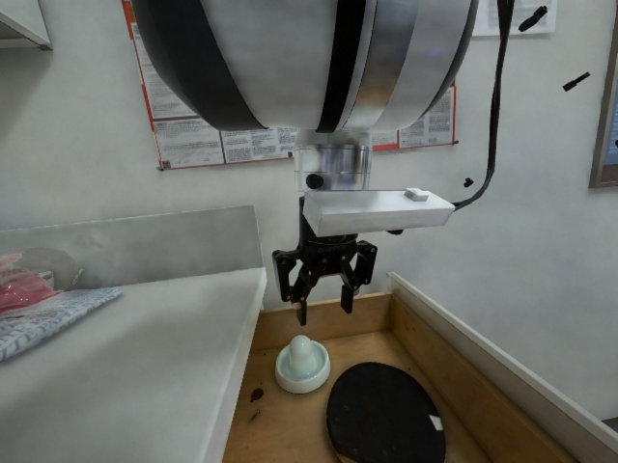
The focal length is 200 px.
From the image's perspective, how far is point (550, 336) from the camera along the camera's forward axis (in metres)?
0.619

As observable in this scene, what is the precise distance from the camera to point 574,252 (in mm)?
571

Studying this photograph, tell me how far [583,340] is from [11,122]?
1.564 m

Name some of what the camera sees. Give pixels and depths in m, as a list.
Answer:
- pale green disc (307,370): 0.364 m
- plastic bag (22,275): 0.287 m

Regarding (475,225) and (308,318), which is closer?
(308,318)

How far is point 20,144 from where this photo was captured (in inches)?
15.57

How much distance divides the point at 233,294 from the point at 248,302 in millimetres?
49

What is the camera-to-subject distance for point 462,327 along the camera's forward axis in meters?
0.281

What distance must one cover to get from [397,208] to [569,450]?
25.6cm

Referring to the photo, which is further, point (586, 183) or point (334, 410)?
point (586, 183)

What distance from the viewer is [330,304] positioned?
44.0 centimetres

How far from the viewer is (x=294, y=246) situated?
19.19 inches

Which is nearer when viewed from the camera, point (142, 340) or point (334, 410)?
point (142, 340)

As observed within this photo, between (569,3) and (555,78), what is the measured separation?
0.150m

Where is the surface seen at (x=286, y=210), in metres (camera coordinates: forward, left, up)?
(0.470, 0.053, 0.049)

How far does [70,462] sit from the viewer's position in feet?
0.452

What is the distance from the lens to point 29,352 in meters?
0.257

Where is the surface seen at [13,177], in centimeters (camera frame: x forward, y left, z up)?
(40.4, 59.5, 10.8)
